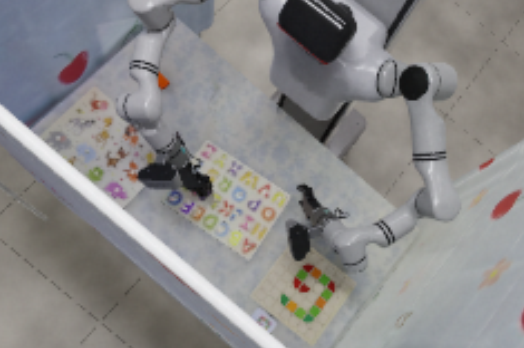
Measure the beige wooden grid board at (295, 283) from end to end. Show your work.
Actual span ≈ 22.2 cm
Edge pixels: (272, 265), (334, 314)
Span in the image = sqrt((334 - 272)^2 + (314 - 265)^2) = 79 px
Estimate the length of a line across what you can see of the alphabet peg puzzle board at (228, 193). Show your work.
Actual span ≈ 23.0 cm
Edge pixels: (203, 231), (247, 166)
Span in the image = sqrt((247 - 203)^2 + (231 - 166)^2) = 78 px
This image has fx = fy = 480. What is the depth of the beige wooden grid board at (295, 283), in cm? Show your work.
Depth = focal length * actual span / span in the image = 480 * 22.2 / 79 = 134.9 cm
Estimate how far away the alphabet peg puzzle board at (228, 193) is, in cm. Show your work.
Depth = focal length * actual span / span in the image = 480 * 23.0 / 78 = 141.5 cm
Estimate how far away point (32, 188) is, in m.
1.993
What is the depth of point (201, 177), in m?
1.201
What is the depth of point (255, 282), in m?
1.332
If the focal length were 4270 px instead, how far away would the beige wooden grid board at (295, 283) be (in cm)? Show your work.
Depth = focal length * actual span / span in the image = 4270 * 22.2 / 79 = 1199.9 cm
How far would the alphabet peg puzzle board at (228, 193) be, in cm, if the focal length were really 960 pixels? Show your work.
Depth = focal length * actual span / span in the image = 960 * 23.0 / 78 = 283.1 cm
